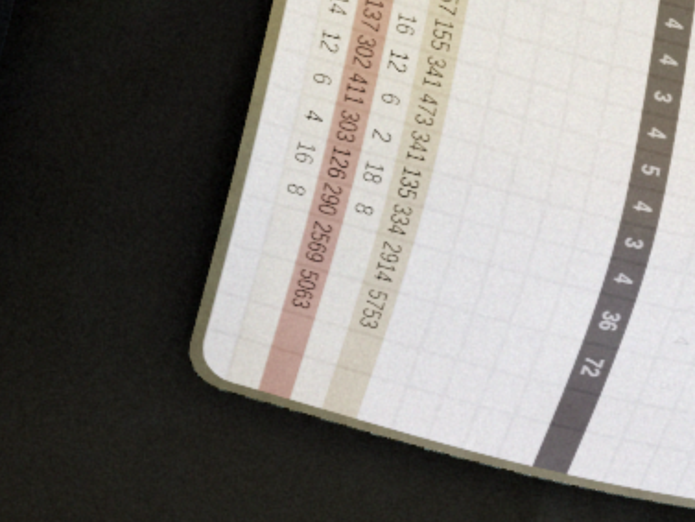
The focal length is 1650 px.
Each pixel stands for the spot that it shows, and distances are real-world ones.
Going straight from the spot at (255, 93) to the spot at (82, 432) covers 6.9 centimetres.
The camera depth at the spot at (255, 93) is 27.6 centimetres.
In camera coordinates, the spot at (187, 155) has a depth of 28.8 centimetres.
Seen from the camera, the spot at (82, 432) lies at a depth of 29.4 centimetres.
